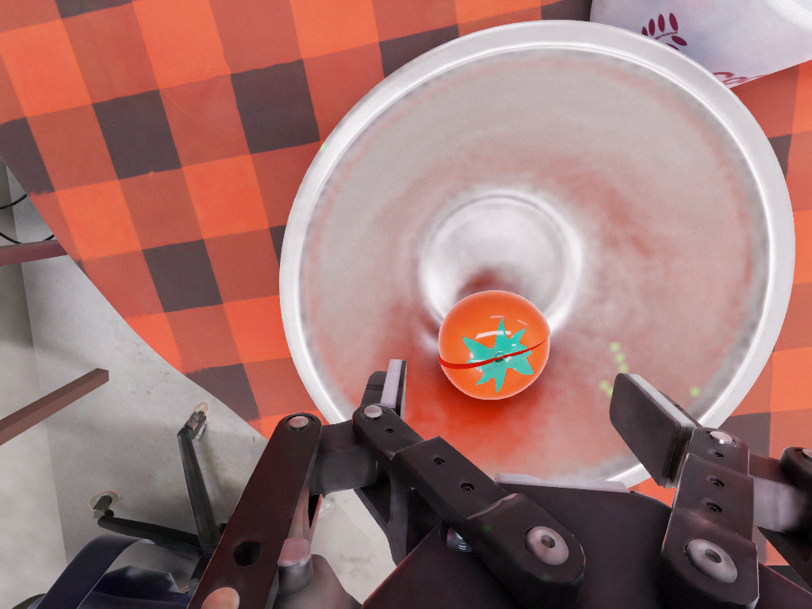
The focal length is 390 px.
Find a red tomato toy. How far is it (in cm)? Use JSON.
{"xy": [479, 338], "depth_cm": 19.2}
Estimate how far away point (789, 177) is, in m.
0.206
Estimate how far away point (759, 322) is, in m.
0.153
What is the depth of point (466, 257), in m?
0.225
